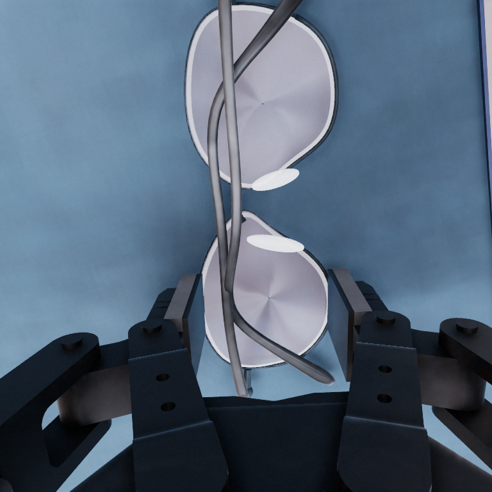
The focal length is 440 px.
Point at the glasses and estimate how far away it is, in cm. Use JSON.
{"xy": [236, 69], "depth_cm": 12.3}
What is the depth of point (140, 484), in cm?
5.7
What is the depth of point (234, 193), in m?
0.13
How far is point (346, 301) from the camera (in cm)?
12.7
